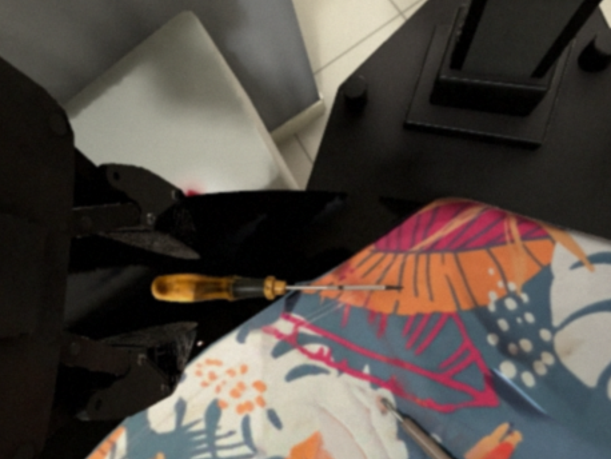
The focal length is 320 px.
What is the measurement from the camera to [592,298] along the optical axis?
0.176 metres

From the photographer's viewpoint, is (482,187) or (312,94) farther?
(312,94)

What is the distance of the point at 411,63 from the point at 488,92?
204 mm

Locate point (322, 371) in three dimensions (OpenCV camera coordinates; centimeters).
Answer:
(0.9, 9.0, 19.5)

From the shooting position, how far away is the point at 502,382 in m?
0.177

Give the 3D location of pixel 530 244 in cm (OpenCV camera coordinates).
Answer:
(12.2, 1.0, 18.7)

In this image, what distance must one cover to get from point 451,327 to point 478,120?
1.952ft

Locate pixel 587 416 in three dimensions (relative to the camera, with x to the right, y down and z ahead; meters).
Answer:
(0.141, 0.095, 0.167)

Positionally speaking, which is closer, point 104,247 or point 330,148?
point 104,247

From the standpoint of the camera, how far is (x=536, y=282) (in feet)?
0.602

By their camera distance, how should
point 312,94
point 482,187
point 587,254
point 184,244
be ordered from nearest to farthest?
point 184,244, point 587,254, point 482,187, point 312,94

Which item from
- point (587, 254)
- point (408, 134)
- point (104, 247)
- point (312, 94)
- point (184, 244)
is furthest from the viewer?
point (312, 94)

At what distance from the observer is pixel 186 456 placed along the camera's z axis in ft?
0.660

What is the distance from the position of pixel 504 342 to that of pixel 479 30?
506mm

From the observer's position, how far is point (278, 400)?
19.7 cm

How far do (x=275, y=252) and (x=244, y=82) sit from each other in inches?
27.90

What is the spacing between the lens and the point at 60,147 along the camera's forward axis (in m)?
0.067

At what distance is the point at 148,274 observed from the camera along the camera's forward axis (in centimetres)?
23.7

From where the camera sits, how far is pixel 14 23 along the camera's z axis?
474 millimetres

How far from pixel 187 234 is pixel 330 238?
0.093 m

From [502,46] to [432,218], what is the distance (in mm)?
481

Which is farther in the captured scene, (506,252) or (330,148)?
(330,148)

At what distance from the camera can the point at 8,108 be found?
0.185 ft
